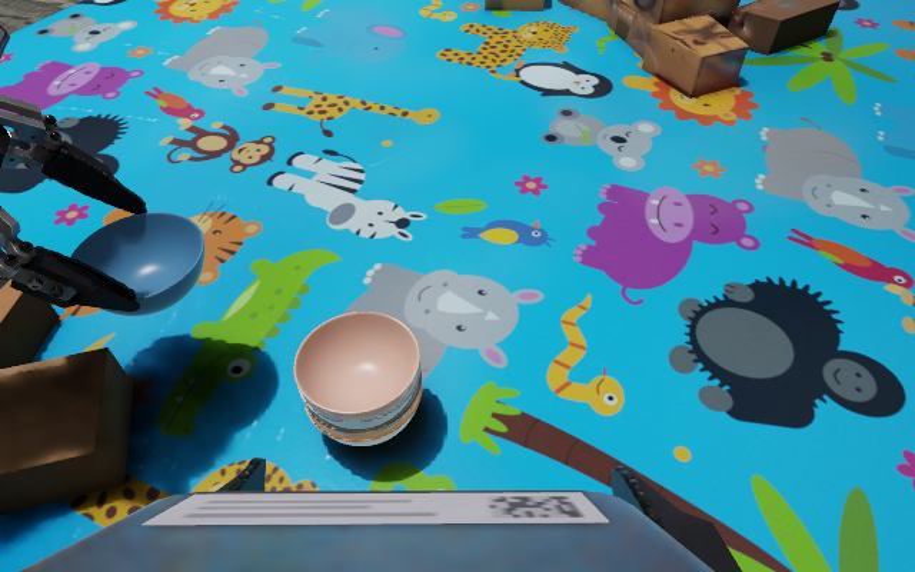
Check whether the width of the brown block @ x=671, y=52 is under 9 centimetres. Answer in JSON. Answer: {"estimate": false}
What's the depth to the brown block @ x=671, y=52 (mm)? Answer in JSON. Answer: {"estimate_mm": 717}
